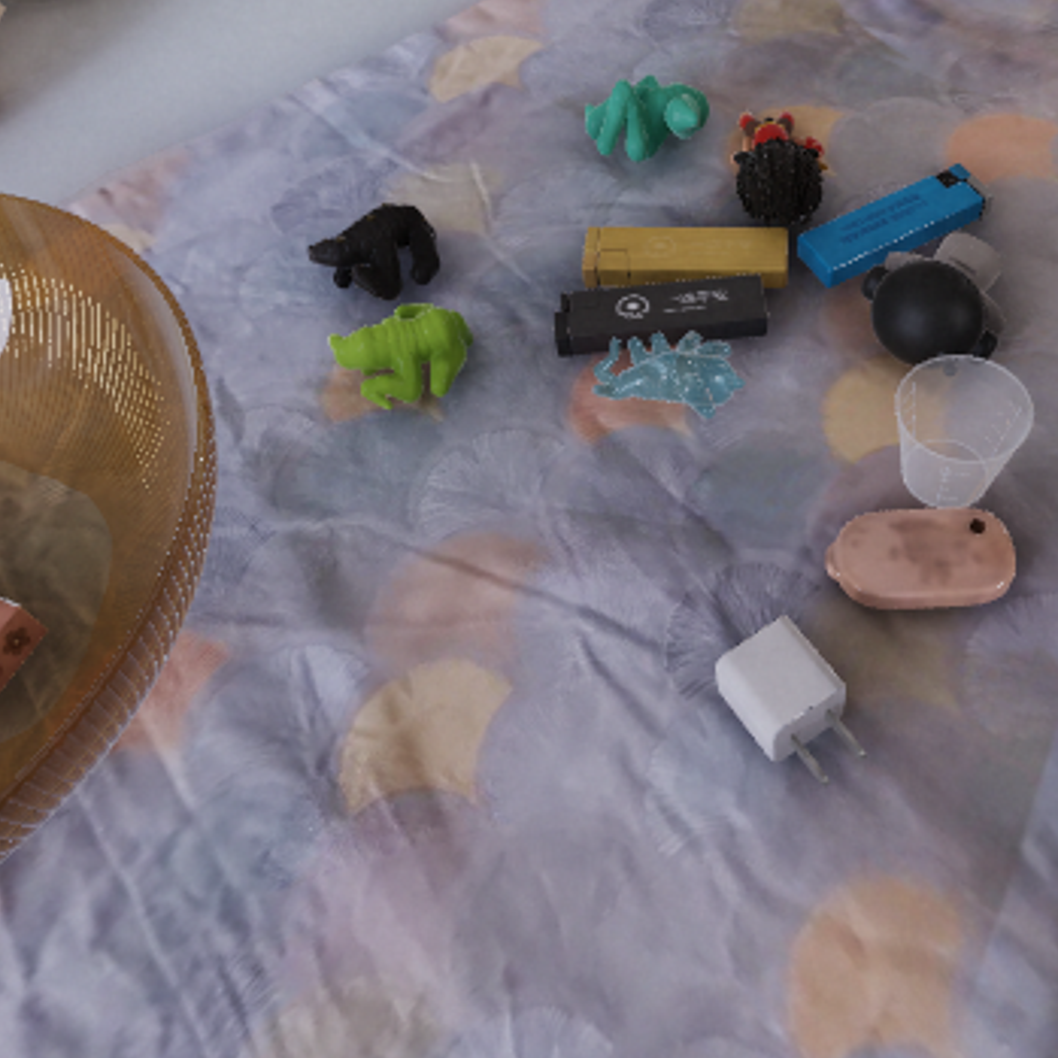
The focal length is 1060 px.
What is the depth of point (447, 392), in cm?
39.1
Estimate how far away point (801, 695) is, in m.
0.297
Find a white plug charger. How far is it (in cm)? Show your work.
Position in the image: (774, 674)
Endpoints: (754, 736), (836, 674)
Size in the image = √((836 - 754)² + (736 - 674)²) = 103 px
Actual size ≈ 3.0 cm
Distance = focal length · actual size / size in the image = 1060 · 3.0 / 103 = 30.9 cm
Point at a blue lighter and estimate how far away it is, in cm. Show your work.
Position in the image: (892, 213)
Endpoints: (806, 264), (982, 185)
Size in the image = √((982 - 806)² + (264 - 185)²) = 193 px
Actual size ≈ 8.1 cm
Distance = focal length · actual size / size in the image = 1060 · 8.1 / 193 = 44.5 cm
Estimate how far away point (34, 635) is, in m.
0.341
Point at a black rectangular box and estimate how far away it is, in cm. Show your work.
Position in the image: (716, 316)
Endpoints: (555, 325), (766, 304)
Size in the image = √((766 - 555)² + (325 - 304)²) = 212 px
Actual size ≈ 7.9 cm
Distance = focal length · actual size / size in the image = 1060 · 7.9 / 212 = 39.5 cm
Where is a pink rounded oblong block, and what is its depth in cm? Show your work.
Position in the image: (932, 574)
Endpoints: (825, 563), (1015, 553)
Size in the image = √((1015 - 825)² + (563 - 553)²) = 190 px
Actual size ≈ 6.0 cm
Distance = focal length · actual size / size in the image = 1060 · 6.0 / 190 = 33.5 cm
